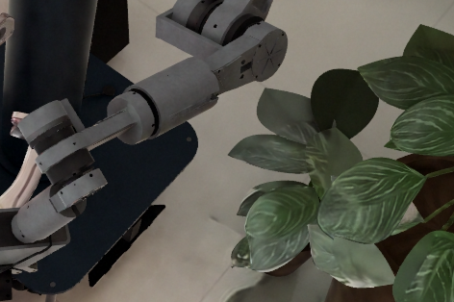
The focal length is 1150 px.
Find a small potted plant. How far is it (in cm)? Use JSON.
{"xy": [303, 132], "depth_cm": 233.7}
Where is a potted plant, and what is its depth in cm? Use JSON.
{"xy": [400, 236], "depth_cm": 215.7}
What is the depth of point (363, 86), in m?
2.392
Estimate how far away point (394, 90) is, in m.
1.760
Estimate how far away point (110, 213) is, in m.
2.343
